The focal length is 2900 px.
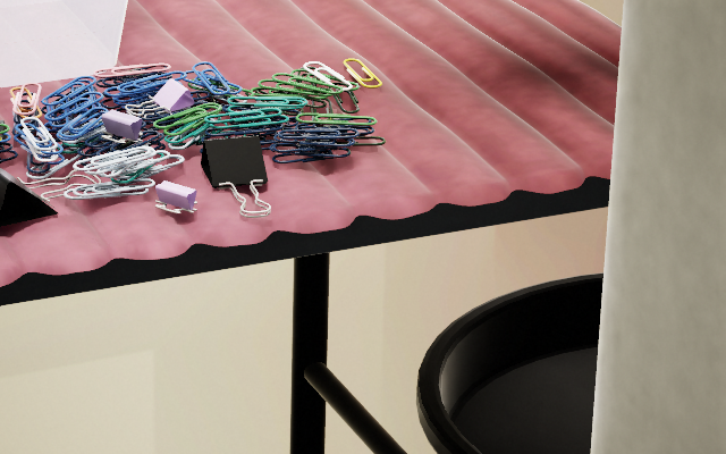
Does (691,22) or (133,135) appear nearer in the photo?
(691,22)

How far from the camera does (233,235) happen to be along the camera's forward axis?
98.4 cm

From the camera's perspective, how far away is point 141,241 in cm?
97.5

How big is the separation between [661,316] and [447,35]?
1.950 feet

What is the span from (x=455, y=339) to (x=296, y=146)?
1.305 ft

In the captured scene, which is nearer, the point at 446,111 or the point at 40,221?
the point at 40,221

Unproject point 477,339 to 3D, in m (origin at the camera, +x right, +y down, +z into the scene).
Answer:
(0.057, 0.056, 1.440)

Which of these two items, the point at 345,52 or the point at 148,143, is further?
the point at 345,52

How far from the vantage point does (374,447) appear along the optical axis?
4.553 feet

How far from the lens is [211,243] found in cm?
98.3

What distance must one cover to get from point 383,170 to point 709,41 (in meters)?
0.500

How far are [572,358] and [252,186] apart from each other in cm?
50.0

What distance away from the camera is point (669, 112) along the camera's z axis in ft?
1.804

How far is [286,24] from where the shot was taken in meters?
1.156

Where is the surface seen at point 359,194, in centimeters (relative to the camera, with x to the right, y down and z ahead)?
(-0.1, -1.1, 101.6)

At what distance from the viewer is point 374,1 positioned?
1.190 m

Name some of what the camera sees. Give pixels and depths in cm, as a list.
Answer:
- blue paper clip (75,93): 105.3 cm
- large black binder clip (15,194): 100.0 cm
- purple binder clip (186,195): 98.7 cm
- yellow paper clip (365,70): 110.8 cm

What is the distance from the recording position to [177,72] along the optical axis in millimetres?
1074
